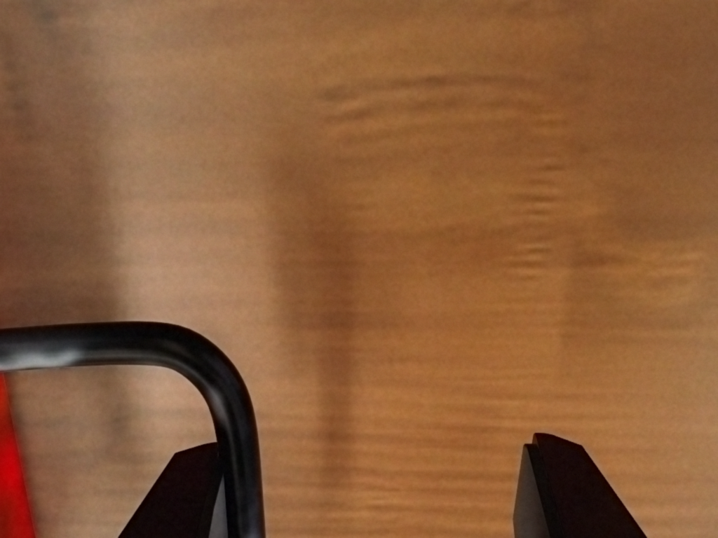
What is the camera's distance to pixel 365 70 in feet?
0.496

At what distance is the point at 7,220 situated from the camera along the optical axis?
16.5 cm

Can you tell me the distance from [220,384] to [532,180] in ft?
0.246

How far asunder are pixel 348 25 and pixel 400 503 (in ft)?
0.384

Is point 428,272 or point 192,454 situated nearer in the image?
point 192,454

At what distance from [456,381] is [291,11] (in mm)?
89

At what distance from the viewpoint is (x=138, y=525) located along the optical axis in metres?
0.127

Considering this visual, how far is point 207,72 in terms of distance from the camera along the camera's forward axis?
15.1 centimetres

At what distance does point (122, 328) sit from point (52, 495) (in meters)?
0.094

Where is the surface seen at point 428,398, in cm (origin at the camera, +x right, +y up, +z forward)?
(1.6, -3.0, 18.6)

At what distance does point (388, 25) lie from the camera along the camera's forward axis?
14.7 cm

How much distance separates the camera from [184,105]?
154 millimetres

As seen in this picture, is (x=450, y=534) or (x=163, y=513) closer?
(x=163, y=513)

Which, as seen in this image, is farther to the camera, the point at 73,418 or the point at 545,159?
the point at 73,418

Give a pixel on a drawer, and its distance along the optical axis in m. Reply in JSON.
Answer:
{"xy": [160, 340], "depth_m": 0.127}

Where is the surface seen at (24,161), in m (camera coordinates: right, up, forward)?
(-0.067, 0.021, 0.160)

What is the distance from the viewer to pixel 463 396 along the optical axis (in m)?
0.186

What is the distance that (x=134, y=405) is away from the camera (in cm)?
18.7
